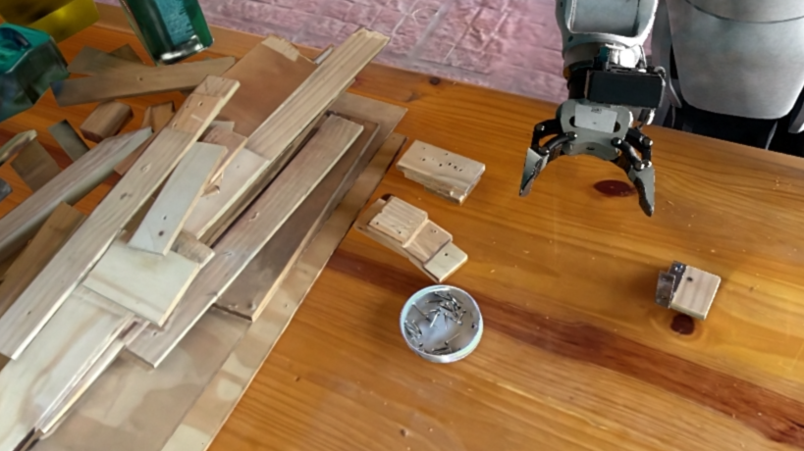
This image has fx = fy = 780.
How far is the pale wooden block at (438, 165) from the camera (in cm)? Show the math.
Real size: about 10.3 cm
Edge pixels: (405, 152), (477, 181)
Apparent size = sqrt((477 - 405)^2 + (181 - 152)^2) = 78 px
Distance = focal length * real size / apparent size = 780 * 10.3 / 78 = 103.0 cm
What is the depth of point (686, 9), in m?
0.999
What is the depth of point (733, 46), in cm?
97.4
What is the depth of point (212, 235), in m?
1.000
